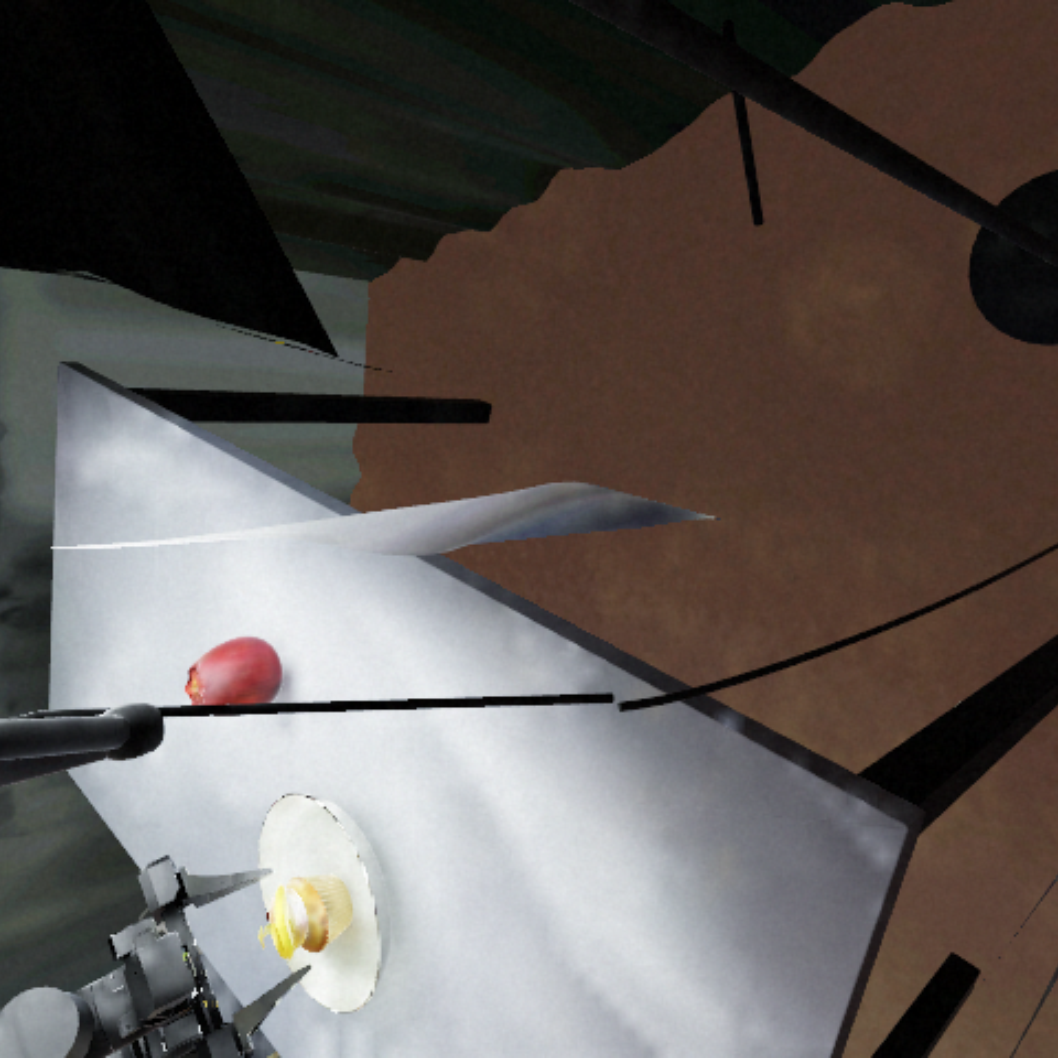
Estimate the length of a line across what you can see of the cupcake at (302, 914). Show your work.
True size ≈ 6.6 cm
Edges: (277, 889), (330, 942)
Size in the image = sqrt((330 - 277)^2 + (942 - 889)^2) = 75 px
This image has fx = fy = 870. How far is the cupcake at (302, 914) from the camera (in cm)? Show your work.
Depth = focal length * true size / size in the image = 870 * 6.6 / 75 = 76.6 cm
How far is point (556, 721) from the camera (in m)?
0.600
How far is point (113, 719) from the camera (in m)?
0.356
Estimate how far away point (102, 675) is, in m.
1.166
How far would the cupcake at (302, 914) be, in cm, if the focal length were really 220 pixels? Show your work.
Depth = focal length * true size / size in the image = 220 * 6.6 / 75 = 19.4 cm
